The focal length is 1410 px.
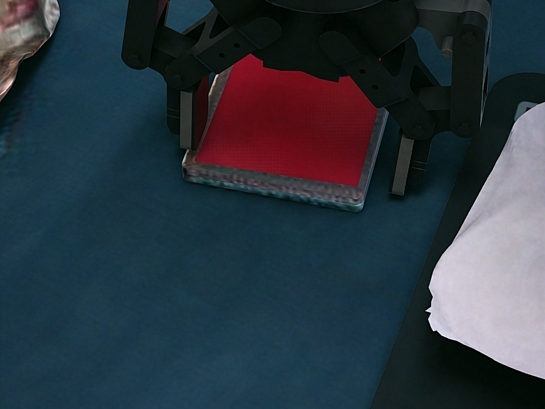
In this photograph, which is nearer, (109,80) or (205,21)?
(205,21)

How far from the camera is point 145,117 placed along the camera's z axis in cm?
64.7

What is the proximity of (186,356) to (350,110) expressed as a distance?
14.5 cm

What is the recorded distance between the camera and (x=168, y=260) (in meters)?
0.589

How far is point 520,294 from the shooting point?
0.517m

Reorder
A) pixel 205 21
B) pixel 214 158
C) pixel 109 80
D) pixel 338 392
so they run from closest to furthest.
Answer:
1. pixel 338 392
2. pixel 205 21
3. pixel 214 158
4. pixel 109 80

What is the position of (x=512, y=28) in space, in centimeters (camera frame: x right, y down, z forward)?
(11.5, -8.5, 67.8)

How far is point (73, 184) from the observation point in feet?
2.034

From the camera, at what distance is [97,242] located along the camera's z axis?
23.50 inches

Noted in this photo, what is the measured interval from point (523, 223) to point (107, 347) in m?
0.170

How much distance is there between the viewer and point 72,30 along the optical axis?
690 millimetres

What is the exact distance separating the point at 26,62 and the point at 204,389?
0.211 meters

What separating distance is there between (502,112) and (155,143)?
15.7cm

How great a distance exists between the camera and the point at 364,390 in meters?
0.541

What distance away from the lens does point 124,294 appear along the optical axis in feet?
1.895

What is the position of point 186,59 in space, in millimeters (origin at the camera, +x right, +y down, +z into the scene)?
(-35, -58, 569)

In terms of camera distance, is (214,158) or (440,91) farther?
(214,158)

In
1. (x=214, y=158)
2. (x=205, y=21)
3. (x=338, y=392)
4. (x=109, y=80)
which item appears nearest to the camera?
(x=338, y=392)

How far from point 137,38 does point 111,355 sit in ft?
0.416

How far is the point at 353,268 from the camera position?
0.582m

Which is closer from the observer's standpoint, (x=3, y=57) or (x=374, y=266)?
(x=374, y=266)

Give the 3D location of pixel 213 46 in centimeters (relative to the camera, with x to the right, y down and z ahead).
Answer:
(-2.3, -6.2, 55.3)

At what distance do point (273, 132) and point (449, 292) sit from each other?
0.452 feet
